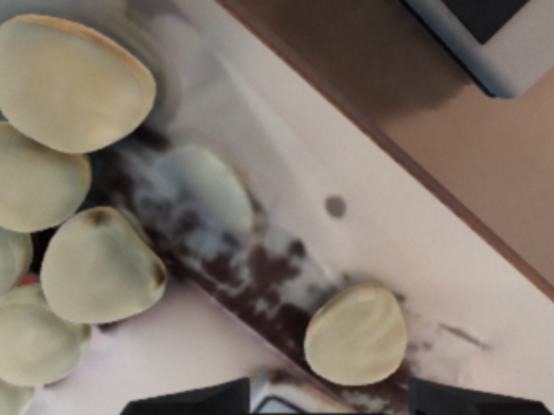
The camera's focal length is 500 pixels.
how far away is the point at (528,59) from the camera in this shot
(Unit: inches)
34.1 inches

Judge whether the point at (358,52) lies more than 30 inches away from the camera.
yes

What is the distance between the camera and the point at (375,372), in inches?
9.5 inches

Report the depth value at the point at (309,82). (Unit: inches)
8.0 inches

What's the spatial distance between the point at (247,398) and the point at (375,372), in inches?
3.0 inches

